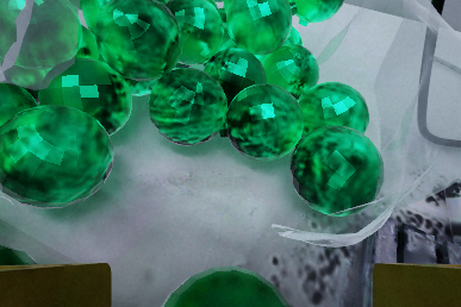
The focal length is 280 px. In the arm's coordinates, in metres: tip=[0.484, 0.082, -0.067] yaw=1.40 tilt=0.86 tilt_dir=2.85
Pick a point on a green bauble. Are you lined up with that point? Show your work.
Green bauble: pixel (145, 29)
Where the gripper would land, going straight down: (237, 299)
Error right in the image ≈ -0.057 m
Error up in the image ≈ 0.124 m
Image right, in the arm's axes = (cos(yaw), sin(yaw)) = (cos(1.40), sin(1.40)) = (0.170, 0.985)
Image up, in the arm's axes = (-sin(yaw), cos(yaw)) = (-0.985, 0.170)
Move = error right × image right + error up × image up = -0.057 × (0.170, 0.985) + 0.124 × (-0.985, 0.170) = (-0.132, -0.035) m
Target = tip + move = (0.484, 0.082) + (-0.132, -0.035) = (0.352, 0.047) m
Length of the move = √((-0.132)² + (-0.035)²) = 0.137 m
Lined up (within 0.02 m)? 0.137 ≥ 0.02, so no
